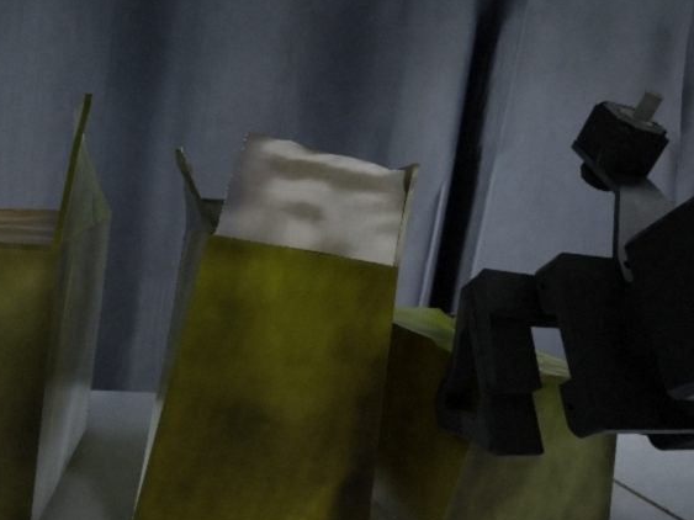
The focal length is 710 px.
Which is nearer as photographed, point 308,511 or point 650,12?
point 308,511

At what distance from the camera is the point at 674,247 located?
219 mm

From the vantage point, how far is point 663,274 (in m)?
0.22

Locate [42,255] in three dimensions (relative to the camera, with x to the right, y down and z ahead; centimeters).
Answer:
(-11.5, -0.2, 26.8)

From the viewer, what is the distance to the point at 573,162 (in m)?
0.61

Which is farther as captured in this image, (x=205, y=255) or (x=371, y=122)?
(x=371, y=122)

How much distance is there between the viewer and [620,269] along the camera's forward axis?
0.26 meters

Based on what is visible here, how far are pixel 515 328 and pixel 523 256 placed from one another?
359 millimetres

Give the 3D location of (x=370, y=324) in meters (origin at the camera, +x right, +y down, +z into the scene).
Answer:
(0.010, 0.027, 0.293)

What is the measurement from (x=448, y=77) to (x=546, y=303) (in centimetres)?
38.2

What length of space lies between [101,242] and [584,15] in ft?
1.47

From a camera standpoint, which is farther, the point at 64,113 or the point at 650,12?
the point at 650,12

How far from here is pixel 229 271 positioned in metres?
0.28

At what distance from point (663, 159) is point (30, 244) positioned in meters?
0.57

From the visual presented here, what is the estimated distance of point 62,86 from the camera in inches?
19.30

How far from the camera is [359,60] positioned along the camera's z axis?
0.59 metres

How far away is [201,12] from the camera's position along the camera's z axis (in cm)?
56.9

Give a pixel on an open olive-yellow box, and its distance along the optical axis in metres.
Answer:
[289,407], 0.287 metres
